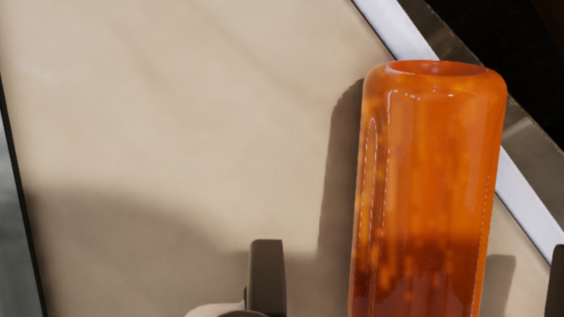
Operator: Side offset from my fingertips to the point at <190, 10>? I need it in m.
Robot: left: 0.051
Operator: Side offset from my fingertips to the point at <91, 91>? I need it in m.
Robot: left: 0.075
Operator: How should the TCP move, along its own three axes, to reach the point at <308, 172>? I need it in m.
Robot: left: 0.024, up: 0.019, forward: 0.014
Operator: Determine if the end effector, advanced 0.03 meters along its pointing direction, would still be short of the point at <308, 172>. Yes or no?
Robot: no
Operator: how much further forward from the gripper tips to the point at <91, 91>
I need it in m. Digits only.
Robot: 0.012
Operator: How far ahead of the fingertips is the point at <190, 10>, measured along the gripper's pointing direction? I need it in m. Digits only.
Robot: 0.009
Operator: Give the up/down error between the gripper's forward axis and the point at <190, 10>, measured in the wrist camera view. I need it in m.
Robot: up: 0.059
